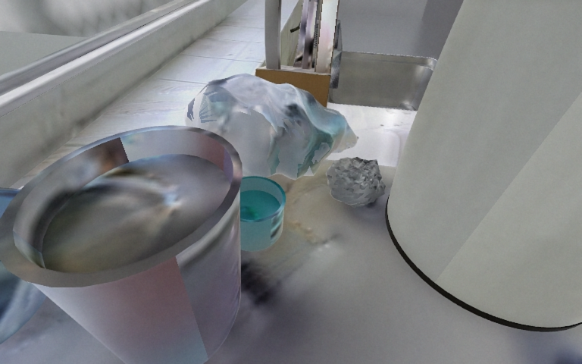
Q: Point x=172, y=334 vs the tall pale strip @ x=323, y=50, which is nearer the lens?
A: point x=172, y=334
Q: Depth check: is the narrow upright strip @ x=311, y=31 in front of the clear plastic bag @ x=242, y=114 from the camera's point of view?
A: No.
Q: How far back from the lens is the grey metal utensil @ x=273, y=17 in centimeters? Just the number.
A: 27.4
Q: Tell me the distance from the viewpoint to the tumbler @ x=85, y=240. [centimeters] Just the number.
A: 8.6
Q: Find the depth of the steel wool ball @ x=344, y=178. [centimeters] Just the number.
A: 21.9
